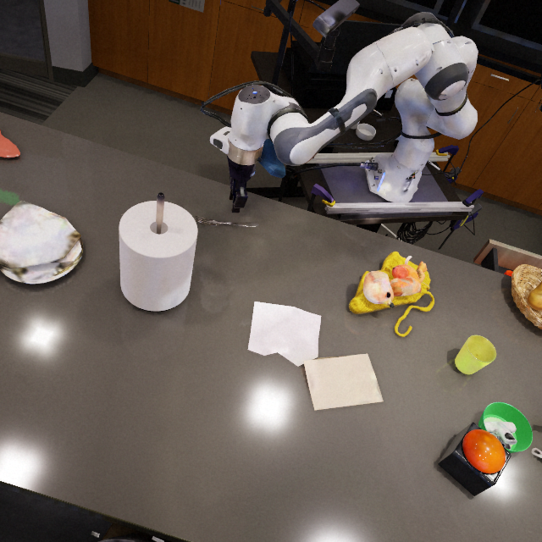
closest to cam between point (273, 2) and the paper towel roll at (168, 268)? Pretty sure it's the paper towel roll at (168, 268).
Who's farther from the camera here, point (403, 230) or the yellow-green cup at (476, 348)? point (403, 230)
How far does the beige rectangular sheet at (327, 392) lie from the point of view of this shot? The depth is 1.20 m.
